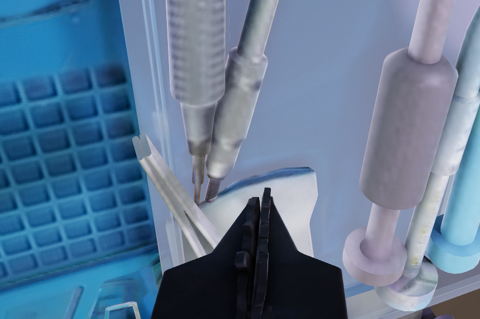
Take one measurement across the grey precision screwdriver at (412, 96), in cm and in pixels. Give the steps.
True size: about 1.8 cm
Edges: (378, 87), (449, 107)
Size in pixels = sqrt((449 - 378)^2 + (107 - 87)^2) = 74 px
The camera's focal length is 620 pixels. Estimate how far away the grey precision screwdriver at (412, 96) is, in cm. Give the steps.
Depth = focal length * true size / size in pixels = 620 * 1.8 / 74 = 15.1 cm
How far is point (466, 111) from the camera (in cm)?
15.6
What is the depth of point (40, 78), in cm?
14.0
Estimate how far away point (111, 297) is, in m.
0.193
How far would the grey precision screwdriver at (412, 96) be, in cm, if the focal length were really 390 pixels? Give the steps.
Depth = focal length * true size / size in pixels = 390 * 1.8 / 74 = 9.5 cm
